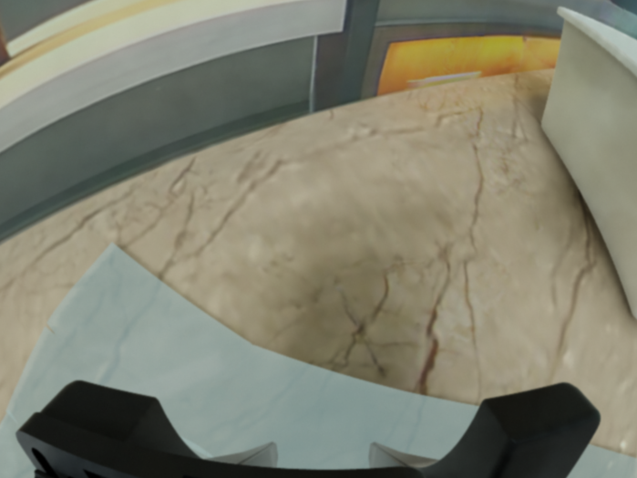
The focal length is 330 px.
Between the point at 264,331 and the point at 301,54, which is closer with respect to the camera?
the point at 264,331

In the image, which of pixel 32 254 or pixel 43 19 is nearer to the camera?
pixel 43 19

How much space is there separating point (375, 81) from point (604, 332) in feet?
0.971

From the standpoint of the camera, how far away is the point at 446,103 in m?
0.308

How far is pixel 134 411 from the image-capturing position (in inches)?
1.58

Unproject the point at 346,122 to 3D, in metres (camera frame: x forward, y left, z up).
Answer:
(0.285, -0.025, 0.104)

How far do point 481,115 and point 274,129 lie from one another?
211mm

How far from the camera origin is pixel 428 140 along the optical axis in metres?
0.270

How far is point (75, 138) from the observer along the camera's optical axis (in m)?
0.191

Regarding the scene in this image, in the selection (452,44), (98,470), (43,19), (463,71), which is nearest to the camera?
(98,470)

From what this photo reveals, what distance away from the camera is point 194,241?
0.212m

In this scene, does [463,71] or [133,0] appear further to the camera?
[463,71]

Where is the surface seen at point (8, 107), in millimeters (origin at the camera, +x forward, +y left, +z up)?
(137, 203, 85)

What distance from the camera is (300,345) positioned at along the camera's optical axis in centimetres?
17.2

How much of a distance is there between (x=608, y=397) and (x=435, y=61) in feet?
1.126

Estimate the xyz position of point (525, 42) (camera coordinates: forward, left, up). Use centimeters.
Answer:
(33.7, -28.5, 26.8)

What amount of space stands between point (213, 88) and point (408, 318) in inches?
8.25

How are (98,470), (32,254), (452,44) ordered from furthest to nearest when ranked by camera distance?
(452,44) → (32,254) → (98,470)

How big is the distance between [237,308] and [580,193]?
30.3 centimetres

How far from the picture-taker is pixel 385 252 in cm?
20.6

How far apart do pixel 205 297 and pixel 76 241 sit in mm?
130

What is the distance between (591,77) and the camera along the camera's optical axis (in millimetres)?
185

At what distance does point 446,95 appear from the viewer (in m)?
0.318
